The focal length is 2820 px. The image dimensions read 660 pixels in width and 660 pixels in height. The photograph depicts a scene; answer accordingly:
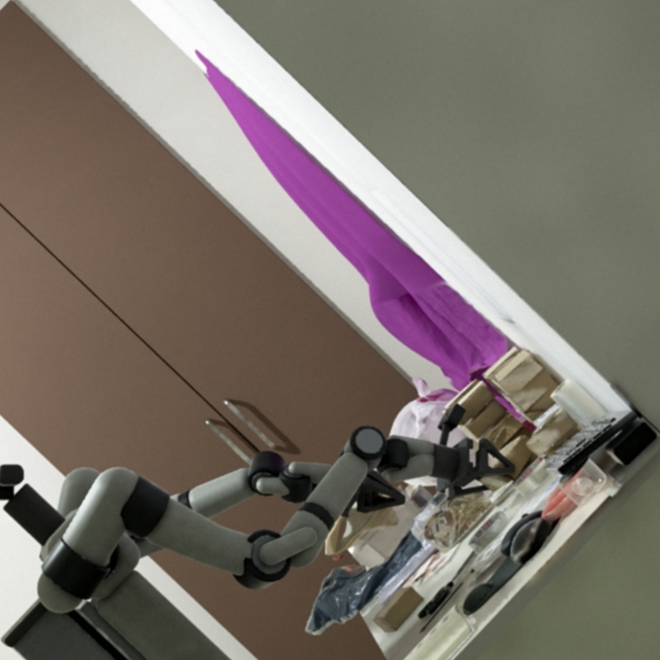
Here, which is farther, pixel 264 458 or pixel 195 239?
pixel 195 239

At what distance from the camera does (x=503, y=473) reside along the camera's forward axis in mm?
4796

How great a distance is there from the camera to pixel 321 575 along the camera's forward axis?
625.9 centimetres

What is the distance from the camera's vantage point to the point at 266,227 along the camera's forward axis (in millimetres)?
6241

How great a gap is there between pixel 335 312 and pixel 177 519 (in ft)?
5.787

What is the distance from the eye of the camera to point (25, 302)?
20.342ft

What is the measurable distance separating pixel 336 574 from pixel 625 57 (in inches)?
57.98

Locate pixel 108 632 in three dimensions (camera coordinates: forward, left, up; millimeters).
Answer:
(4647, 365, -498)

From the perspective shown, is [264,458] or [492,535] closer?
[492,535]

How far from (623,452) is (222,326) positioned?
214.4cm

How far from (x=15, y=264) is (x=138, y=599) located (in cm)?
170.9

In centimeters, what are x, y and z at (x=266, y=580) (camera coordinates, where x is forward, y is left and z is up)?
(457.8, 10.3, -40.6)

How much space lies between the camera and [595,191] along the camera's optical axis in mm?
4205

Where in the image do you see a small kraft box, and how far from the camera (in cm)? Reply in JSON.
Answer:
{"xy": [403, 600], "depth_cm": 479.8}

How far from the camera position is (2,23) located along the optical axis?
6.180 m

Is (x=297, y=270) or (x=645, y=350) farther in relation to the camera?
(x=297, y=270)

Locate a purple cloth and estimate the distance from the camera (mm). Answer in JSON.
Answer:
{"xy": [455, 348], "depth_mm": 5281}

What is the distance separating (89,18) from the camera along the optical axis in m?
6.203

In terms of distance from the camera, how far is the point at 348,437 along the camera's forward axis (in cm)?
625.4
